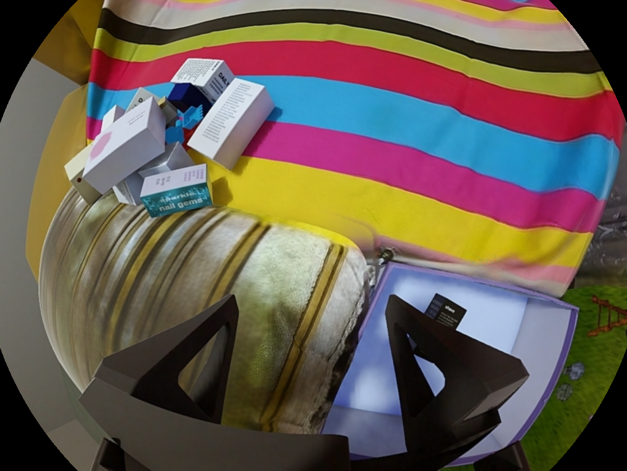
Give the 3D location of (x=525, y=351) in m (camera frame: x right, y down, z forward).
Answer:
(0.338, 0.185, 0.219)

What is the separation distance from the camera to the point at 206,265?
0.522 ft

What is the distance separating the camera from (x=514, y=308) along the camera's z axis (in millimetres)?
260

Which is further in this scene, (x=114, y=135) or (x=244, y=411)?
(x=114, y=135)

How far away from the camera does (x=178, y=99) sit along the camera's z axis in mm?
181

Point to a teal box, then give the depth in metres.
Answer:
(153, 192), 0.167 metres

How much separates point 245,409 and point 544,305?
0.407 meters

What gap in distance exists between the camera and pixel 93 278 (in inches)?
5.92

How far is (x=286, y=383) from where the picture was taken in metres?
0.140

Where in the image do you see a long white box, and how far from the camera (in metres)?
[229,116], 0.183 metres

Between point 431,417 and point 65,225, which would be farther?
point 65,225

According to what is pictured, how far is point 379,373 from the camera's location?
0.289 m

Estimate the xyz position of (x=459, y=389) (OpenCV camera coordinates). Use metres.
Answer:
(0.042, 0.044, 0.046)

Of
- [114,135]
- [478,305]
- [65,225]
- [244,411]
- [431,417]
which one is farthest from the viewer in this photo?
[478,305]

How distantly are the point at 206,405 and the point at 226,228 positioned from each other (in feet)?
0.458

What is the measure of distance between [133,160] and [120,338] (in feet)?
0.515

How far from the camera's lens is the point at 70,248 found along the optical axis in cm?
16.6

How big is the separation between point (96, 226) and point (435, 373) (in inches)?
19.60

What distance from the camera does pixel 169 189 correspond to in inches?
6.75
